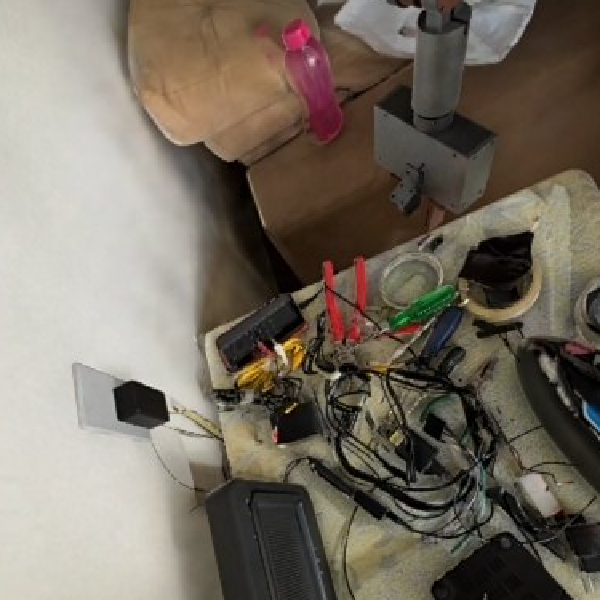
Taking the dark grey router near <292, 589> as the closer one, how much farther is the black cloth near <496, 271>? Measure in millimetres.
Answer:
195mm
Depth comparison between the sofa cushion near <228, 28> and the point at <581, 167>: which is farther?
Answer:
The point at <581, 167>
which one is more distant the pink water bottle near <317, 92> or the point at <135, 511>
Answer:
The pink water bottle near <317, 92>
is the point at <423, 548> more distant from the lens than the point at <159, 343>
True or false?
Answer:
False
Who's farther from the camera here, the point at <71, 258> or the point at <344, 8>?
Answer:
The point at <344, 8>
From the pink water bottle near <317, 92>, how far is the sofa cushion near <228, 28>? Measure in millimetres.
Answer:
269mm
